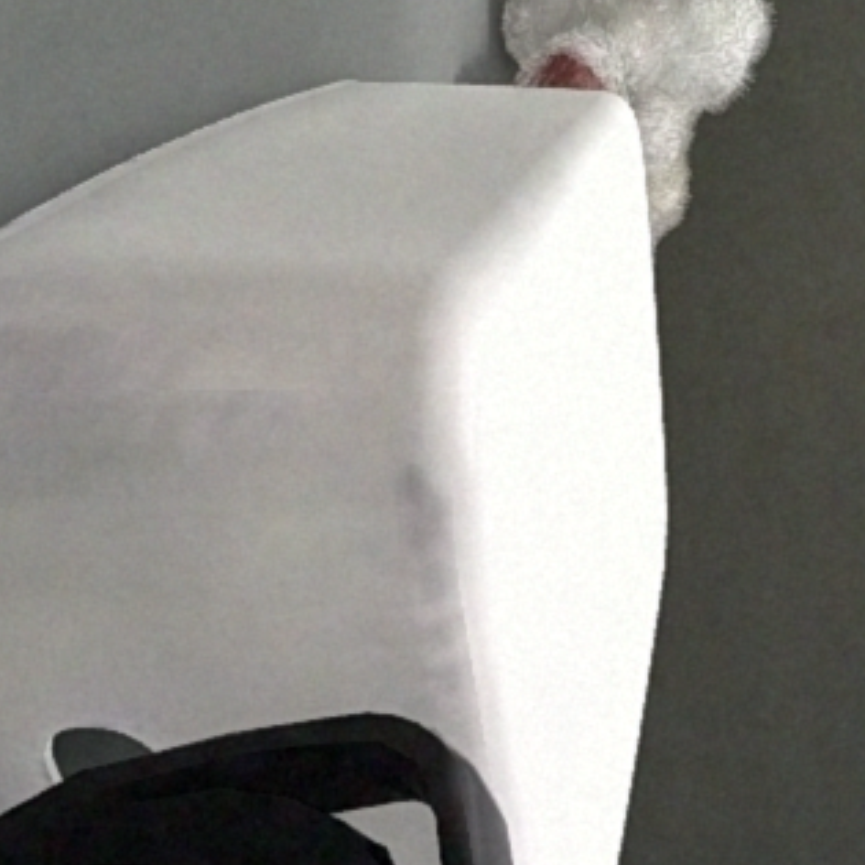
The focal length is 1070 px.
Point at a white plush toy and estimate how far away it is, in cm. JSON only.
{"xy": [605, 15], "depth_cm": 51.9}
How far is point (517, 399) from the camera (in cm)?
15.7
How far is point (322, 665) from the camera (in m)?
0.140
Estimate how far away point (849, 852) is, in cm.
73.9
